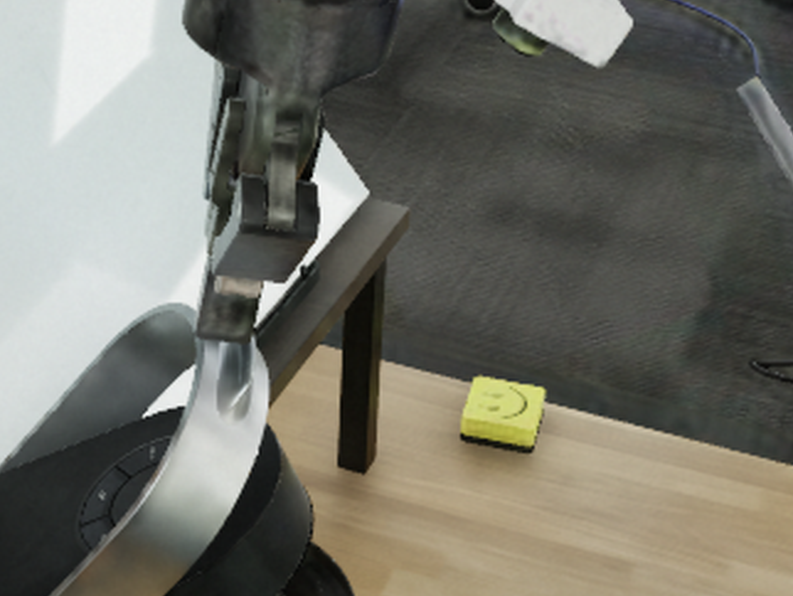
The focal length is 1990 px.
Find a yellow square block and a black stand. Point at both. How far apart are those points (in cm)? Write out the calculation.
Yellow square block: at (520, 410), depth: about 136.3 cm
Black stand: at (296, 341), depth: about 112.9 cm
Gap in the image plane: about 18.2 cm
Depth gap = 136.3 - 112.9 = 23.4 cm
Distance = sqrt(gap in the image plane^2 + depth gap^2) = sqrt(18.2^2 + 23.4^2) = 29.6 cm
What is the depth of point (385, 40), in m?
0.687
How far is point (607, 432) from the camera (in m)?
1.376
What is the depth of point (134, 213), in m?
1.097
